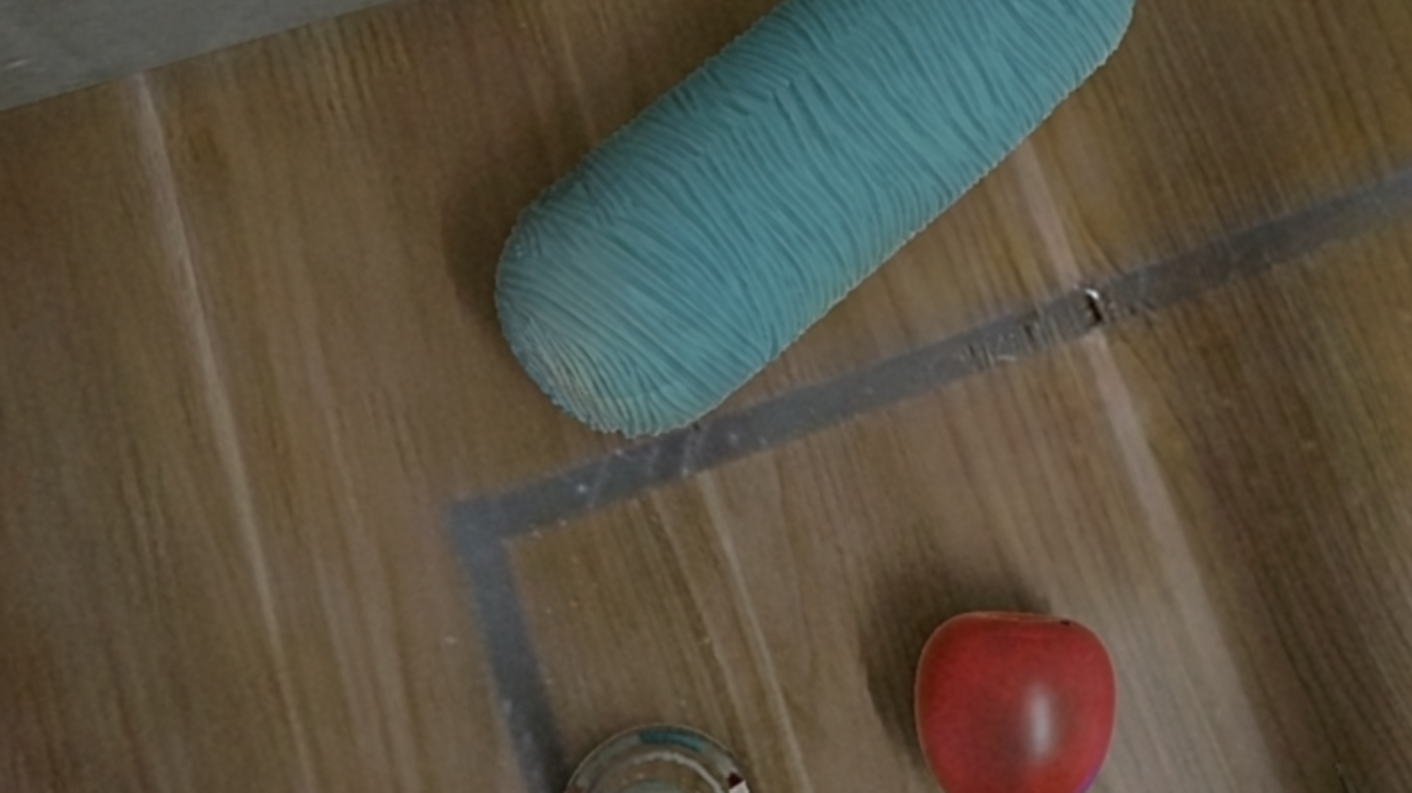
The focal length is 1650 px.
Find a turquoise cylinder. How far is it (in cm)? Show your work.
Pixel: (808, 89)
Edges: (734, 40), (903, 245)
Size in the image = √((903 − 734)² + (245 − 40)²) = 266 px
Physical size ≈ 10.2 cm
Distance = focal length × physical size ÷ size in the image = 1650 × 10.2 ÷ 266 = 63.3 cm
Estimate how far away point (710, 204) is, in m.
0.592
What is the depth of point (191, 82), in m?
0.689
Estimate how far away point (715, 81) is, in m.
0.621
